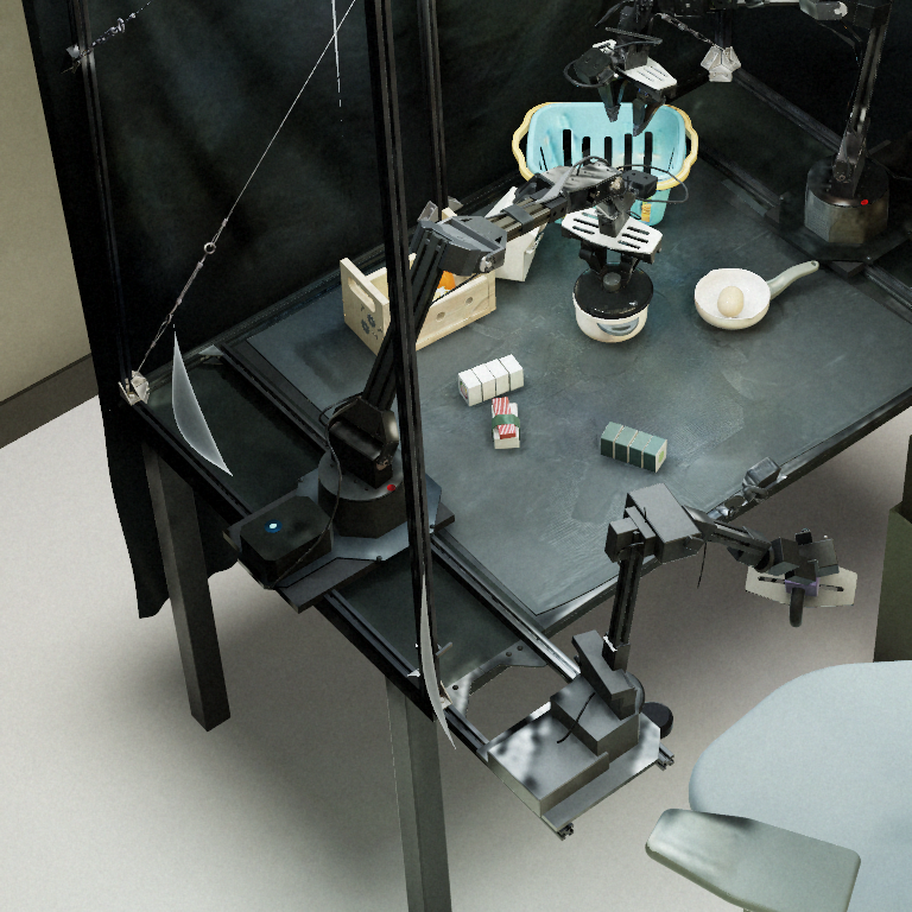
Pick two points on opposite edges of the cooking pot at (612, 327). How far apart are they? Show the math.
Actual size: about 10.2 cm
Edges: (576, 318), (643, 325)
Size in pixels = sqrt((643 - 576)^2 + (325 - 318)^2) = 67 px
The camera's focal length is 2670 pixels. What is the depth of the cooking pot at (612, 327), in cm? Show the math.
Depth = focal length * actual size / size in pixels = 2670 * 10.2 / 67 = 406.5 cm
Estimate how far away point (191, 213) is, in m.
3.853
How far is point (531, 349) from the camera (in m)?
4.006
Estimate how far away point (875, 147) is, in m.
4.252
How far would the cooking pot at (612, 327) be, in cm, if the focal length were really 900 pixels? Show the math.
Depth = focal length * actual size / size in pixels = 900 * 10.2 / 67 = 137.0 cm
